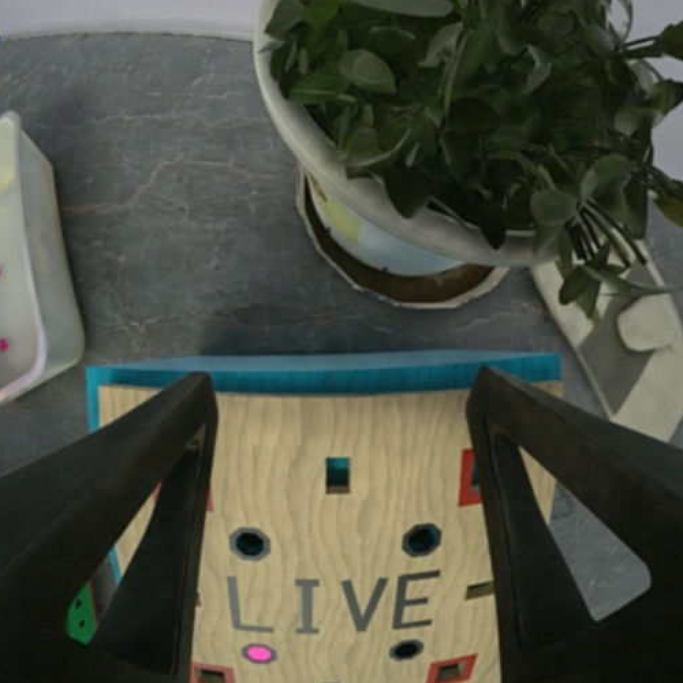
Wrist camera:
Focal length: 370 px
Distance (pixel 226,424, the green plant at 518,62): 17.6 centimetres
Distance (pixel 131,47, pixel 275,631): 43.1 centimetres
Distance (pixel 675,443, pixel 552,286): 24.5 centimetres
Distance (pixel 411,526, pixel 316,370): 5.9 centimetres
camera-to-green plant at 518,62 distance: 11.2 centimetres
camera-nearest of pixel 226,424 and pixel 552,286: pixel 226,424
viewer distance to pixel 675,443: 26.9 centimetres
